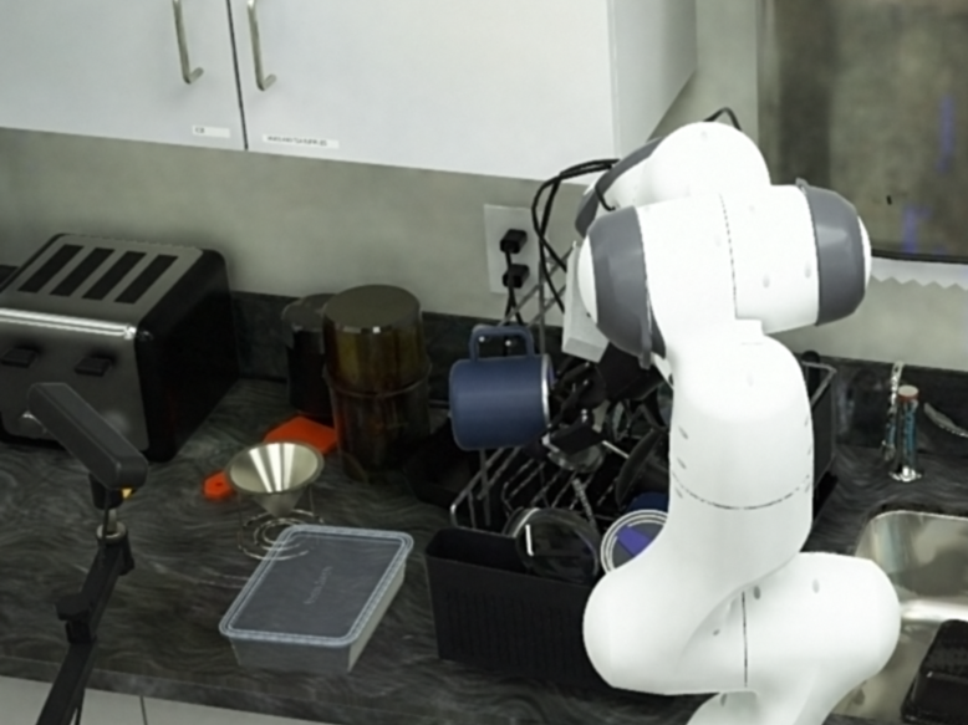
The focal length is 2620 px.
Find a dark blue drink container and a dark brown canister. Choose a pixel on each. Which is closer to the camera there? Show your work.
Dark blue drink container: pixel (498, 407), depth ≈ 254.8 cm
Dark brown canister: pixel (376, 444), depth ≈ 296.1 cm
Compare the depths: 254.8 < 296.1
Answer: dark blue drink container
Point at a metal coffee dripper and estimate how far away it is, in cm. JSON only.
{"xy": [274, 466], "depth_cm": 289.8}
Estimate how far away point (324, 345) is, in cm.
294.5
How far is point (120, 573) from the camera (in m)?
2.276
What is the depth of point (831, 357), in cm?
302.3
